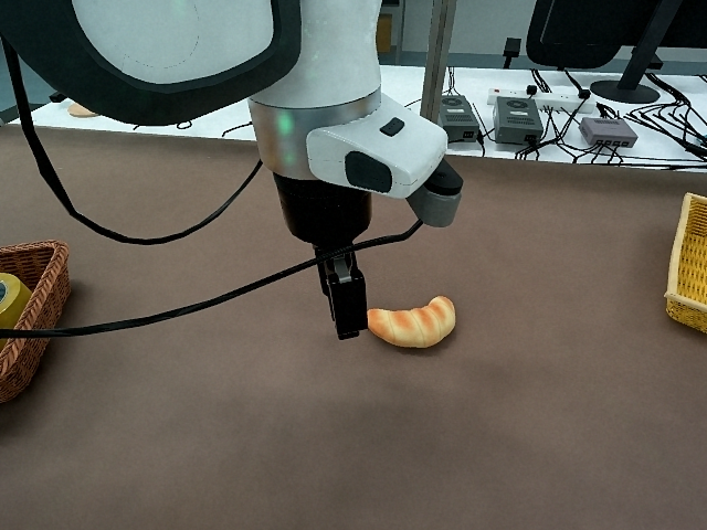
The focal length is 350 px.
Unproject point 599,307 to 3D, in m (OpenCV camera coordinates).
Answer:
(0.360, 0.062, 0.512)

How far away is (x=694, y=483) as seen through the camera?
35.4cm

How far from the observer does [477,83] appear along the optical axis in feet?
4.023

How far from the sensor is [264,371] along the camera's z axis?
44.5 centimetres

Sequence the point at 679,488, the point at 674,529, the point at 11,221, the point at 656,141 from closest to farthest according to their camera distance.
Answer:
the point at 674,529 → the point at 679,488 → the point at 11,221 → the point at 656,141

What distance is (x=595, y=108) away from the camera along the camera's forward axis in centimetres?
106.1

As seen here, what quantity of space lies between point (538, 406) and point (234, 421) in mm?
354

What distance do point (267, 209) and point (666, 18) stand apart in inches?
49.30

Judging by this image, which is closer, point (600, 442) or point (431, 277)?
point (600, 442)

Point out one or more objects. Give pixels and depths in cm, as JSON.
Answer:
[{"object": "croissant", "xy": [422, 324], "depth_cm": 44.9}]

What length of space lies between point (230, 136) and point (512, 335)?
33.25 inches

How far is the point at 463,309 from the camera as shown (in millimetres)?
512

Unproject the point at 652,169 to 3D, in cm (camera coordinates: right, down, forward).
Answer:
(67.0, -21.4, 78.4)

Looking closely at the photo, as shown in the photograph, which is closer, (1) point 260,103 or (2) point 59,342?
(1) point 260,103

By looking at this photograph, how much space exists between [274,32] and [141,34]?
5.1 centimetres

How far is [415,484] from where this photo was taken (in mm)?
356

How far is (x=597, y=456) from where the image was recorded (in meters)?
0.372

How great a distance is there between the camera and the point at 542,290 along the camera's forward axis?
53.6cm
